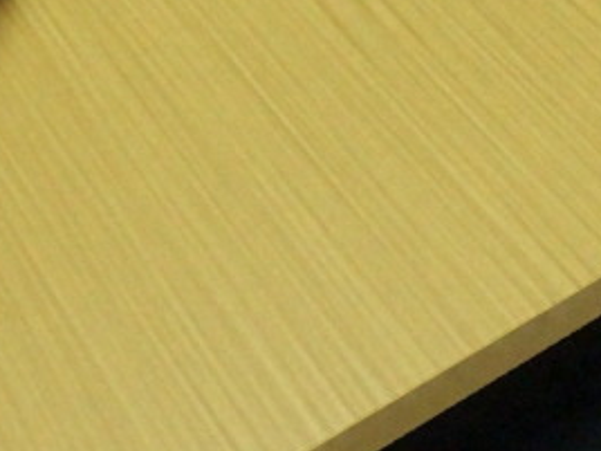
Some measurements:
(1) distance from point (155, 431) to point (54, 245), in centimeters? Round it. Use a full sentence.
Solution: The straight-line distance between point (155, 431) and point (54, 245) is 4 centimeters.
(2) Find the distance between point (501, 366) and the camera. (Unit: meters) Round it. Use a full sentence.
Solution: In camera coordinates, point (501, 366) has a depth of 0.21 meters.
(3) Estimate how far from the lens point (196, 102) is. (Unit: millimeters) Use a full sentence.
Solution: The camera is separated from point (196, 102) by 214 millimeters.
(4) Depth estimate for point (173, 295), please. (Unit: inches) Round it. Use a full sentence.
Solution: Point (173, 295) sits 7 inches from the camera.
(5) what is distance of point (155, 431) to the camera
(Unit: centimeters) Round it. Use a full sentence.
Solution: From where the picture was taken, point (155, 431) is about 17 centimeters away.
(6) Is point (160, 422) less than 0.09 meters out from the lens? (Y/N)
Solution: N
